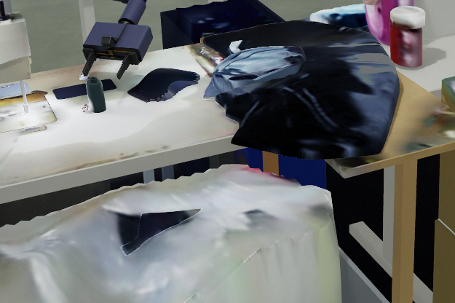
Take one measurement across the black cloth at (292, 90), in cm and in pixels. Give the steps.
True size ≈ 44.4 cm
Edge pixels: (215, 97), (399, 82)
Apparent size = √((399 - 215)² + (97 - 82)²) = 185 px
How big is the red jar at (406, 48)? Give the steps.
True size ≈ 10.5 cm
Edge pixels: (406, 28), (406, 67)
Apparent size = 67 - 28 = 39 px
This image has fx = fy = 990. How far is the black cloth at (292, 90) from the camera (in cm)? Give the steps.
Depth = focal length · true size / apparent size = 990 · 44.4 / 185 = 237.6 cm
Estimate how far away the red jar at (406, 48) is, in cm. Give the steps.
Depth = focal length · true size / apparent size = 990 · 10.5 / 39 = 266.5 cm
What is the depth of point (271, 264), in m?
1.912
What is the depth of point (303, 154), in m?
2.132
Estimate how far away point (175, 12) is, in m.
3.526
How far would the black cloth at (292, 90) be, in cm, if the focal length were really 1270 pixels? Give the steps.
Depth = focal length · true size / apparent size = 1270 · 44.4 / 185 = 304.8 cm
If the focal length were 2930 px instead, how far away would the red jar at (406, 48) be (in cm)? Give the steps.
Depth = focal length · true size / apparent size = 2930 · 10.5 / 39 = 788.8 cm
